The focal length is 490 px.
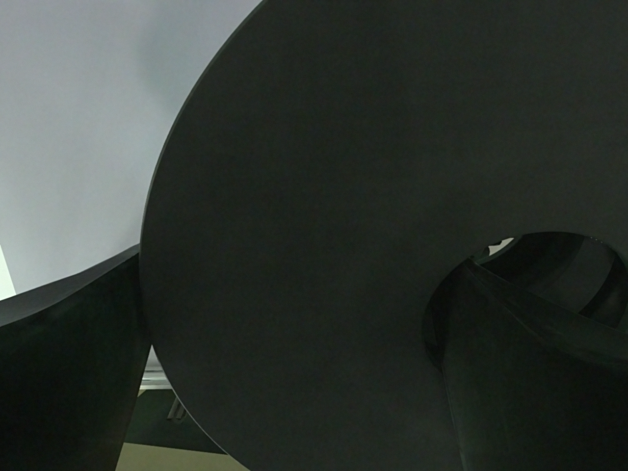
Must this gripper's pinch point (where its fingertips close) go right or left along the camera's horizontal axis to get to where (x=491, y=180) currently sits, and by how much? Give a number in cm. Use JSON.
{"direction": "right", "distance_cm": 4.3}

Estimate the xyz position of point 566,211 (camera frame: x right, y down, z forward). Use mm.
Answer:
(58, -6, 111)

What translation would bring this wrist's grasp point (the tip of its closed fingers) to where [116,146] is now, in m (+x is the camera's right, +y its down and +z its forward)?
(-0.379, -0.173, 0.797)

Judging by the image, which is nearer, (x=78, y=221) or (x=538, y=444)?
(x=538, y=444)

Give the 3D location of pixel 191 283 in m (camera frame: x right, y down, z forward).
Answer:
(-0.031, 0.012, 0.121)

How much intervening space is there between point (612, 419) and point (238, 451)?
0.120 metres

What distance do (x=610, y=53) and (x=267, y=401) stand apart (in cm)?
12.0

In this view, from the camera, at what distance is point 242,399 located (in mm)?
142

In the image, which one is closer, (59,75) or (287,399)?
(287,399)

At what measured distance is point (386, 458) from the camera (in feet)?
0.514

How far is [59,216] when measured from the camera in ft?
3.281

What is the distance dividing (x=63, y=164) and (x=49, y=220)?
132 millimetres

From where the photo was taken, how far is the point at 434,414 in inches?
5.75

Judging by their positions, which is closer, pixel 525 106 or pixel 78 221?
pixel 525 106

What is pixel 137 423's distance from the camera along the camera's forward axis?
999 mm

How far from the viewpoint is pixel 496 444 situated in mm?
98

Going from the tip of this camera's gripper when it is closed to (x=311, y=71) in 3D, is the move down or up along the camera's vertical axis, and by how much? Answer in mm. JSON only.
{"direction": "up", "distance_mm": 33}

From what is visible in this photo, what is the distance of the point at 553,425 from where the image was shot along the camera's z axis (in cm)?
7.7

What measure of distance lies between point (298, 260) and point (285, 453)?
0.074 metres

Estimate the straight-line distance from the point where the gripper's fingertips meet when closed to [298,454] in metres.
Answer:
0.071

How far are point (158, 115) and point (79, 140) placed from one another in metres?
0.166

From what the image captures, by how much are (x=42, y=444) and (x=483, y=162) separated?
0.101 metres

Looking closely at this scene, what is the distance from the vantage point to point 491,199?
0.109 meters

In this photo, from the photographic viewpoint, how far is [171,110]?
0.910 m

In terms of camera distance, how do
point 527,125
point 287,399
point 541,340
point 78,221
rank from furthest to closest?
point 78,221 > point 287,399 > point 527,125 > point 541,340

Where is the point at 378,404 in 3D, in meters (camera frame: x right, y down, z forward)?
(0.019, 0.050, 0.144)

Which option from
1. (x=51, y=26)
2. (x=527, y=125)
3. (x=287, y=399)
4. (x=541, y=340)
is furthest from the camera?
(x=51, y=26)
